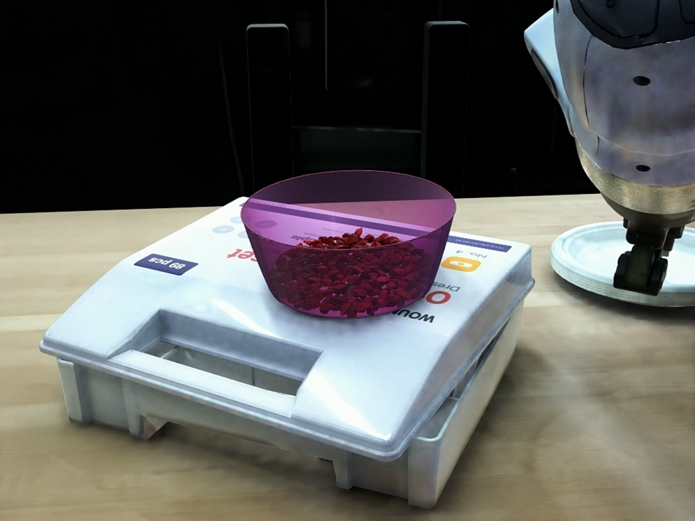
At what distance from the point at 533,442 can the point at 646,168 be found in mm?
172

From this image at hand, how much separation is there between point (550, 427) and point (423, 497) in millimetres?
109

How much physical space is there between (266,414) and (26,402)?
0.602ft

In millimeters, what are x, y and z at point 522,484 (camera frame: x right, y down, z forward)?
(90, 114, 447)

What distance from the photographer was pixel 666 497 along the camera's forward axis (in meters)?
0.435

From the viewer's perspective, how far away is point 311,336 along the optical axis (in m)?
0.459

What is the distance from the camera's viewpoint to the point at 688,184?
15.66 inches

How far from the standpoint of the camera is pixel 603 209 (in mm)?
883

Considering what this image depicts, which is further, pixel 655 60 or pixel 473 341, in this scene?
pixel 473 341

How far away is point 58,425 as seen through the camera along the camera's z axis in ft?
1.650

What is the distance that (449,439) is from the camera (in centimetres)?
43.3

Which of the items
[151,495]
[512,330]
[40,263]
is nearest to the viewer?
[151,495]

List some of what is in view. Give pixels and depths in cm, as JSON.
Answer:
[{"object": "pink bowl", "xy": [355, 273], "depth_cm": 44.0}]

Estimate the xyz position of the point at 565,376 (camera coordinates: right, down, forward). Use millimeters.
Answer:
(138, 73, 554)

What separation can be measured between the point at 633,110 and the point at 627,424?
0.235 m

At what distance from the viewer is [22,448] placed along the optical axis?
48.1 centimetres

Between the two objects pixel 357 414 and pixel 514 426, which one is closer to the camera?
pixel 357 414

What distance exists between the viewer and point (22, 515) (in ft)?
1.395
